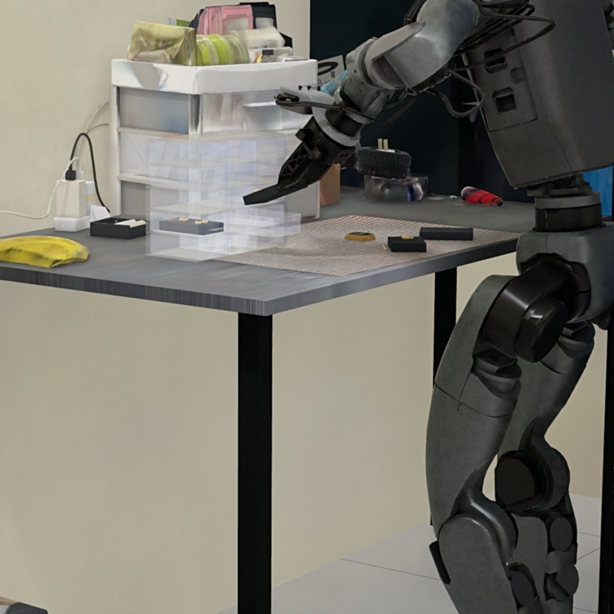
### Checking: how far is the yellow cloth near (20, 249) from my camera right now? No need to be exact.
around 2.7 m

### Please report the distance between the lens and the surface at (548, 604). No need to be exact.
around 3.0 m

### Where along the depth axis is the black ribbed disc near (376, 167), counting from the camera? No need to be exact.
around 3.3 m

### Identify the one closer to the camera: the red toy near (468, 195) or the clear plastic organizer near (180, 219).
the clear plastic organizer

